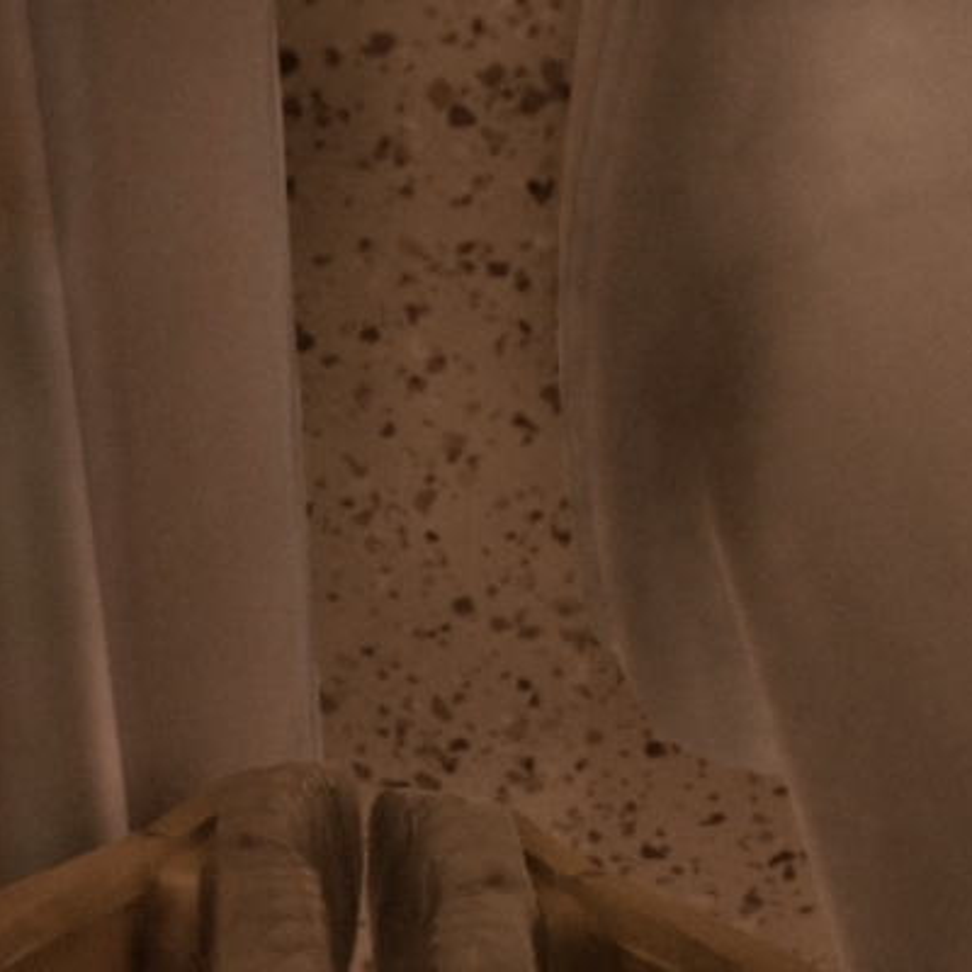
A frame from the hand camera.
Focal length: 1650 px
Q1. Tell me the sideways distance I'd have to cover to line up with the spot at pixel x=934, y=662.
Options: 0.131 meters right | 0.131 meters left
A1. 0.131 meters right

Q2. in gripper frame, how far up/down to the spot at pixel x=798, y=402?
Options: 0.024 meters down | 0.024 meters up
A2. 0.024 meters up

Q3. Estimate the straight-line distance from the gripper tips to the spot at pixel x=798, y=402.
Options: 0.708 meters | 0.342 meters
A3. 0.342 meters

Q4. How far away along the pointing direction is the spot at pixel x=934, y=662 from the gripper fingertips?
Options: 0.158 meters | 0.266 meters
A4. 0.158 meters

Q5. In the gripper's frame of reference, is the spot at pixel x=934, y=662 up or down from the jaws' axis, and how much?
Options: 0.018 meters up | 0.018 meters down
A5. 0.018 meters down

